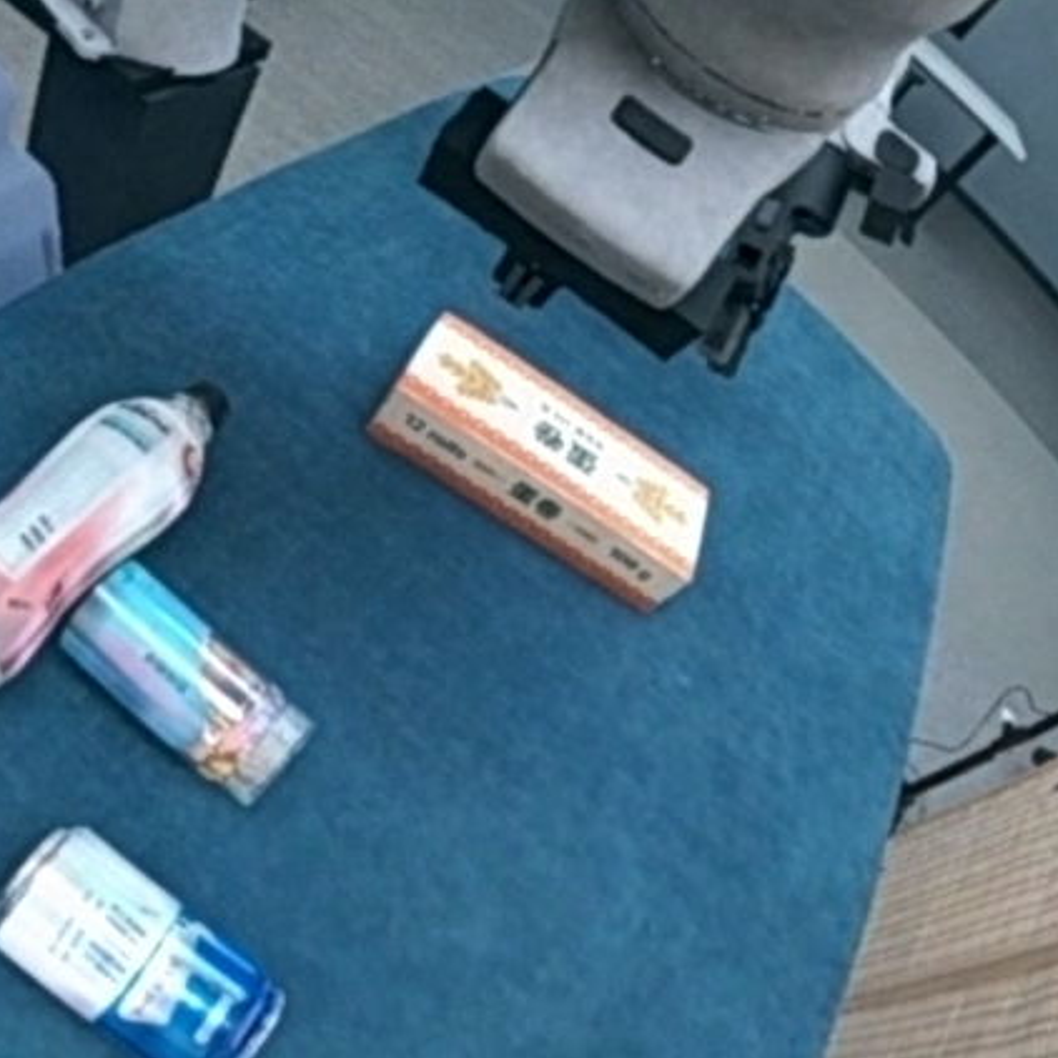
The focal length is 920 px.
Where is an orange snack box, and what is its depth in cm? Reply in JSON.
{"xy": [547, 434], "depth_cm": 58.1}
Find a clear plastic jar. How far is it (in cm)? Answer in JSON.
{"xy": [154, 640], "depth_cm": 39.5}
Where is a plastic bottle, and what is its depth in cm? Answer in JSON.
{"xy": [94, 475], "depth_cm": 40.9}
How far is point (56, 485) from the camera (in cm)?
40.0
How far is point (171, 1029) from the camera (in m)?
0.308
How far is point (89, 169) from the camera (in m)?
0.752
